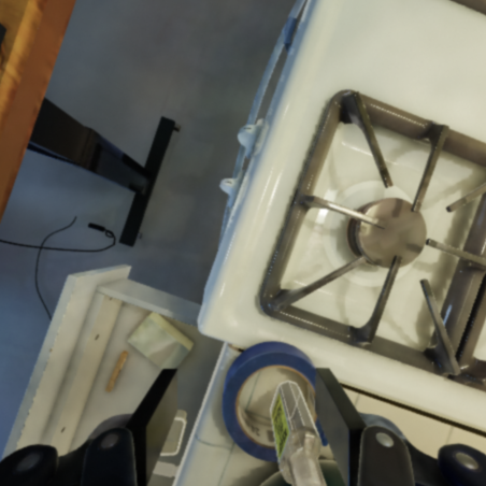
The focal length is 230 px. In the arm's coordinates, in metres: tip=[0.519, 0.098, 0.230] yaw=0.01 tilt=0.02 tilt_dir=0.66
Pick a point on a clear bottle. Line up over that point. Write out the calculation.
Clear bottle: pixel (287, 427)
Where the gripper would land: (243, 305)
Offset right in the image ≈ 0.037 m
Offset up in the image ≈ -0.086 m
Image right, in the arm's axes = (cos(yaw), sin(yaw)) = (cos(0.01), sin(0.01)) = (1.000, 0.010)
Image up, in the arm's axes = (-sin(yaw), cos(yaw)) = (-0.010, 1.000)
Move = offset right × image right + offset up × image up = 0.037 × (1.000, 0.010) + (-0.086) × (-0.010, 1.000) = (0.038, -0.086) m
Target = tip + move = (0.519, 0.098) + (0.038, -0.086) = (0.557, 0.012) m
Distance to move = √(0.038² + (-0.086)²) = 0.094 m
Lined up before moving (within 0.02 m)? 0.094 ≥ 0.02, so no
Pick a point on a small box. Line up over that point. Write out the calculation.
Small box: pixel (167, 342)
Where the gripper would land: (243, 305)
Offset right in the image ≈ -0.130 m
Offset up in the image ≈ -0.102 m
Image right, in the arm's axes = (cos(yaw), sin(yaw)) = (cos(0.01), sin(0.01)) = (1.000, 0.010)
Image up, in the arm's axes = (-sin(yaw), cos(yaw)) = (-0.010, 1.000)
Move = offset right × image right + offset up × image up = -0.130 × (1.000, 0.010) + (-0.102) × (-0.010, 1.000) = (-0.129, -0.103) m
Target = tip + move = (0.519, 0.098) + (-0.129, -0.103) = (0.390, -0.005) m
Distance to move = √((-0.129)² + (-0.103)²) = 0.165 m
Lined up before moving (within 0.02 m)? 0.165 ≥ 0.02, so no
